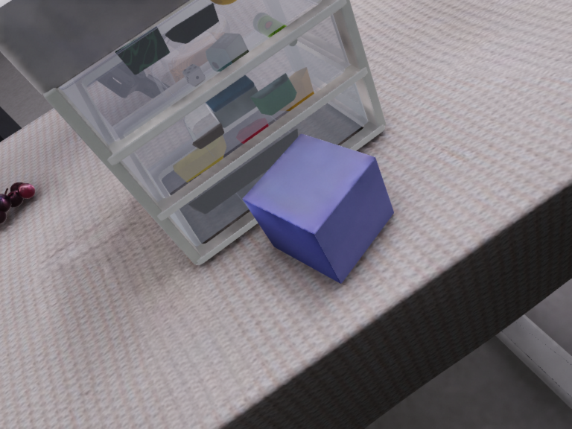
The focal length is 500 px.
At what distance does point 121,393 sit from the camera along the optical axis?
1.229 ft

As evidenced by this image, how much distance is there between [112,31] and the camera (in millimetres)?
295

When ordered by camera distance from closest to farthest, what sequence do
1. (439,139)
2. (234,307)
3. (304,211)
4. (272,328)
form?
(304,211), (272,328), (234,307), (439,139)

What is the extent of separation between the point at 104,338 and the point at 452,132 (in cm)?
33.8

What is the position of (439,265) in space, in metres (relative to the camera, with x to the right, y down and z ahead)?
(0.106, 0.035, 0.344)

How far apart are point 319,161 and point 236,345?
0.15 metres

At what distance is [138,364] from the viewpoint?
0.39m

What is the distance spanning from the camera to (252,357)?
0.35 meters

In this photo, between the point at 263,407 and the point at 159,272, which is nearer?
the point at 263,407

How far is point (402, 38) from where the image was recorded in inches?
20.85

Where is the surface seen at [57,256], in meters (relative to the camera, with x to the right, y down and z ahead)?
(-0.234, 0.043, 0.512)

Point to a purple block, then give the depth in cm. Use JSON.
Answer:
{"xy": [317, 191], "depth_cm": 34.1}

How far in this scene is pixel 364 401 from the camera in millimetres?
402

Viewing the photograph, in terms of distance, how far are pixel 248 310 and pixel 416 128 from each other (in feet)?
0.70

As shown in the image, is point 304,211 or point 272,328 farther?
point 272,328

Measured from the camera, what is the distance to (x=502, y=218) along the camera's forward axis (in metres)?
0.35

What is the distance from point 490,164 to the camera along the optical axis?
38.2cm

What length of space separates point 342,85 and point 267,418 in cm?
25.7
